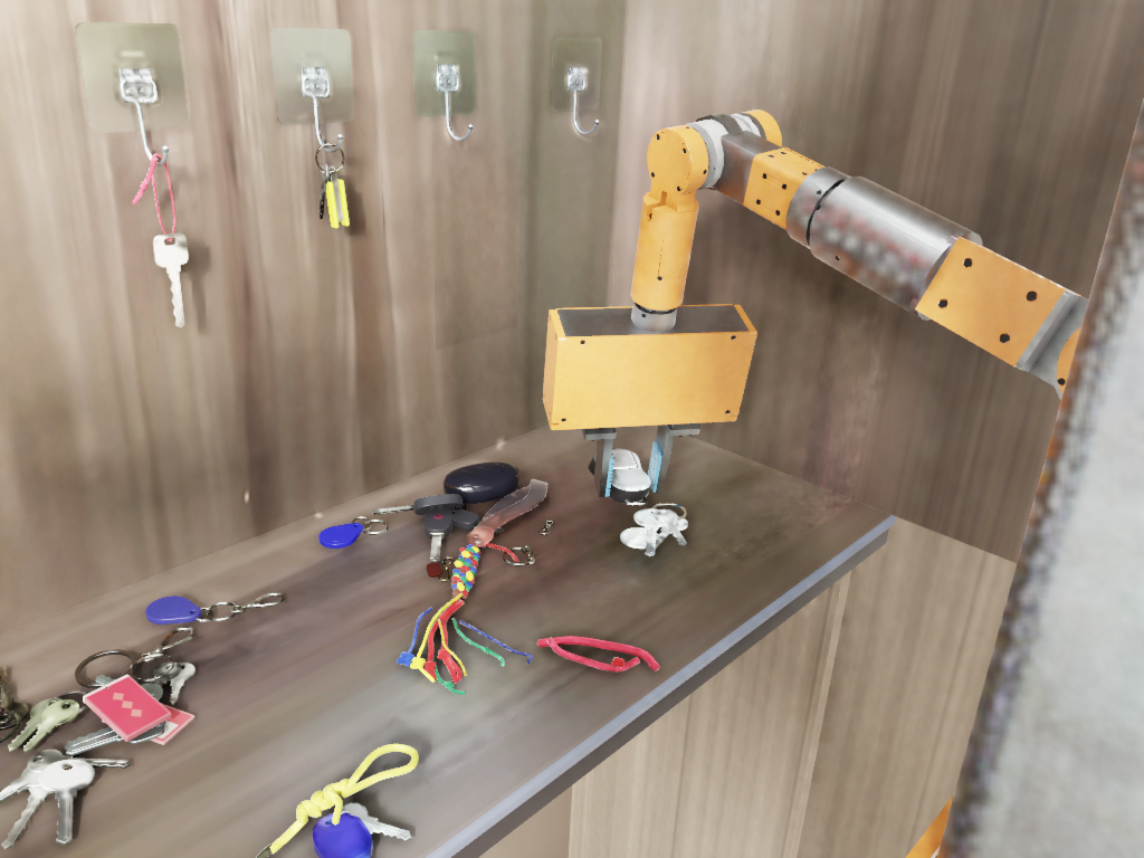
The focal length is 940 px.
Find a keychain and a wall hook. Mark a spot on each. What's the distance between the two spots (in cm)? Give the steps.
Keychain: at (175, 609), depth: about 67.9 cm
Wall hook: at (151, 68), depth: about 61.1 cm
Gap across the image: about 36.3 cm
Depth gap = 67.9 - 61.1 = 6.8 cm
Straight-line distance = sqrt(gap across the image^2 + depth gap^2) = sqrt(36.3^2 + 6.8^2) = 36.9 cm
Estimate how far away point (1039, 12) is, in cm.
67.5
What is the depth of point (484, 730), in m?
0.588
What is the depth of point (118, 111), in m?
0.604
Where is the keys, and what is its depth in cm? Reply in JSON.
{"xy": [334, 830], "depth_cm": 50.2}
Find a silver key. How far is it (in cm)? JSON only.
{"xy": [173, 674], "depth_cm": 61.5}
